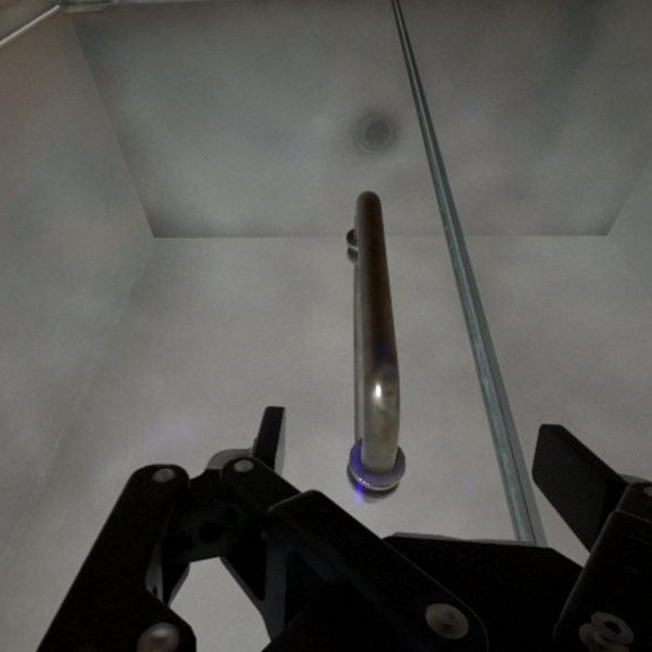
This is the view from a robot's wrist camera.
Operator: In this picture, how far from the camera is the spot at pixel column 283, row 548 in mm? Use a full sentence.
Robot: From where the picture was taken, the spot at pixel column 283, row 548 is about 88 millimetres away.
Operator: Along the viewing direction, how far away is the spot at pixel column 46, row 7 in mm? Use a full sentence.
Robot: The spot at pixel column 46, row 7 is at a depth of 972 millimetres.
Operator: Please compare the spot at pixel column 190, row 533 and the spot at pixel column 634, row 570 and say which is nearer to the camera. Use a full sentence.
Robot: Between the spot at pixel column 190, row 533 and the spot at pixel column 634, row 570, the one more in the foreground is the spot at pixel column 634, row 570.
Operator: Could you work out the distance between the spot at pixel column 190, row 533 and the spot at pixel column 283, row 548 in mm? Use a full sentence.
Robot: The Euclidean distance from the spot at pixel column 190, row 533 to the spot at pixel column 283, row 548 measures 29 millimetres.
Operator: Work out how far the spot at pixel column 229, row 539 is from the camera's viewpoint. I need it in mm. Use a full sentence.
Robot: The camera sees the spot at pixel column 229, row 539 at a depth of 108 millimetres.
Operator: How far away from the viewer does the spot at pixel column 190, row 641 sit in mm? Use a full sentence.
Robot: In this image, the depth of the spot at pixel column 190, row 641 is roughly 65 millimetres.
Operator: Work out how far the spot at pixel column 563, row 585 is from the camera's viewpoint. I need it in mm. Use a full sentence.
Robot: The camera is separated from the spot at pixel column 563, row 585 by 85 millimetres.
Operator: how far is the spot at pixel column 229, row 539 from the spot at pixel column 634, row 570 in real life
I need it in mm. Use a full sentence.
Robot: Taking depth into account, the spot at pixel column 634, row 570 and the spot at pixel column 229, row 539 are 82 millimetres apart.
